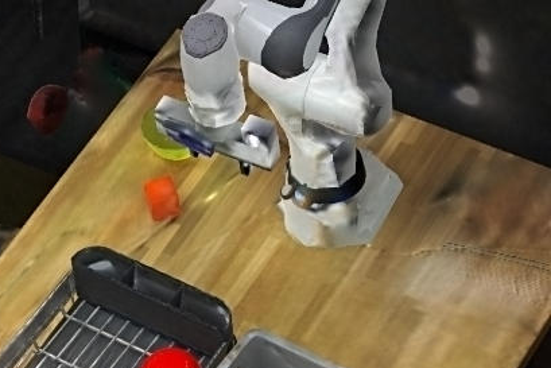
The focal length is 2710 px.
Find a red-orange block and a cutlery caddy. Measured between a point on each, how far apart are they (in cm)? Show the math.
Red-orange block: at (166, 202), depth ≈ 472.3 cm
Cutlery caddy: at (177, 314), depth ≈ 443.6 cm
Offset in the image plane ≈ 19.0 cm
Depth offset = 472.3 - 443.6 = 28.7 cm
Straight-line distance = √(offset in the image plane² + depth offset²) = √(19.0² + 28.7²) = 34.4 cm
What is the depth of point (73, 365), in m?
4.50
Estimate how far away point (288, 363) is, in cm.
442.5
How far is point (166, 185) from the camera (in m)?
4.74
